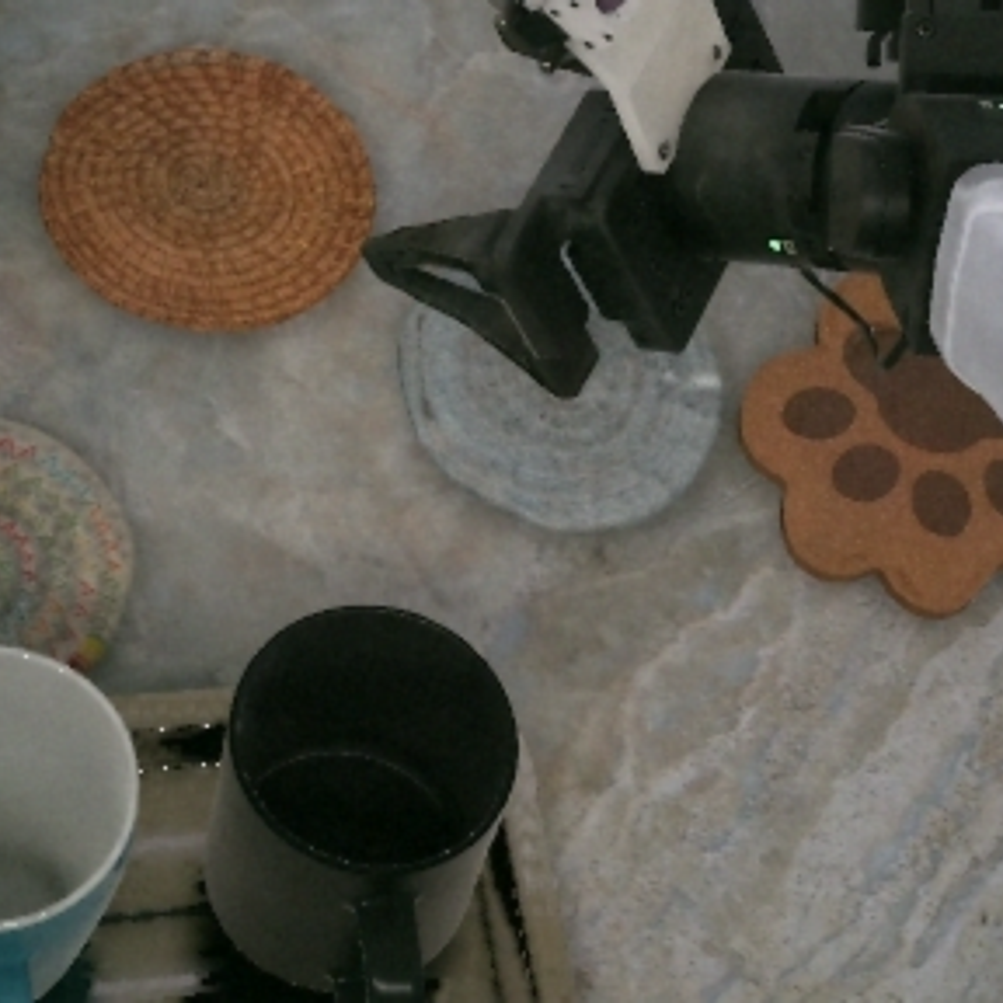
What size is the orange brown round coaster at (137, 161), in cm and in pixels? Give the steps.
Physical size ≈ 10.8 cm
Edges: (38, 191), (371, 191)
Size in pixels = 371 − 38 = 333 px
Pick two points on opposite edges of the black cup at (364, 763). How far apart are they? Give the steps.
Physical size ≈ 11.7 cm
Edges: (282, 978), (421, 616)
Size in pixels = √((421 − 282)² + (978 − 616)²) = 388 px
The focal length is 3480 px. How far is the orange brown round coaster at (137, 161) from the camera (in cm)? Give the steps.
Depth = focal length × physical size ÷ size in pixels = 3480 × 10.8 ÷ 333 = 112.9 cm
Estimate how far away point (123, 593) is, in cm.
106.4
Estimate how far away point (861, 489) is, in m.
1.137
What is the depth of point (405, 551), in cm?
110.0
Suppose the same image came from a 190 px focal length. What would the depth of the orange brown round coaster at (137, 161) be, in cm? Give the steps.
Depth = focal length × physical size ÷ size in pixels = 190 × 10.8 ÷ 333 = 6.2 cm
